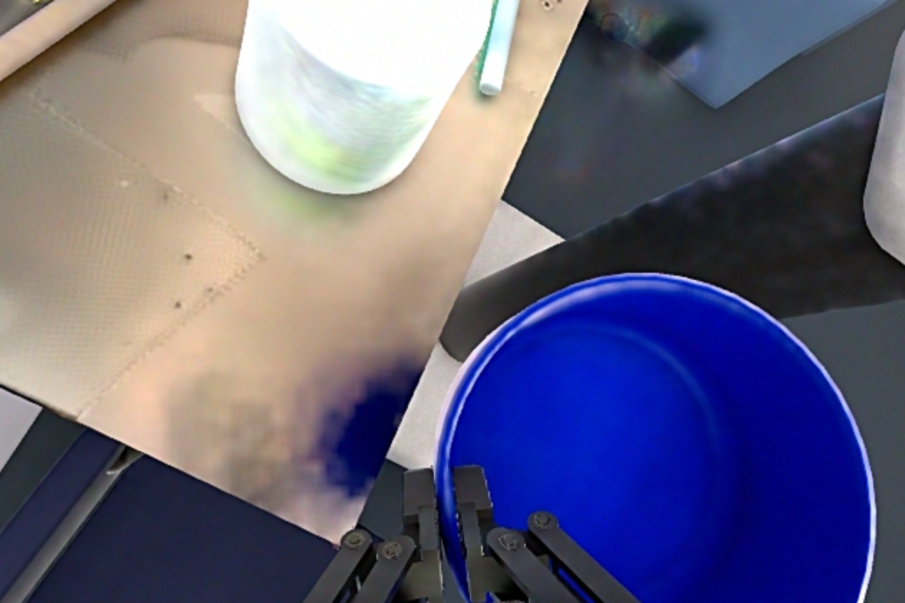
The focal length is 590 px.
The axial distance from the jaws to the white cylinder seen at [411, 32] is 96 mm.
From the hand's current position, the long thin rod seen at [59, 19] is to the left.
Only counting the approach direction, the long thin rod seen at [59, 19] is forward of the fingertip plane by 155 mm.
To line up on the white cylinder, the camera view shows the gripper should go up.
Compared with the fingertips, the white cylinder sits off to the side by 6 mm to the left.
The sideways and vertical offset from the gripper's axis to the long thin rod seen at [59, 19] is 161 mm to the left and 126 mm up.
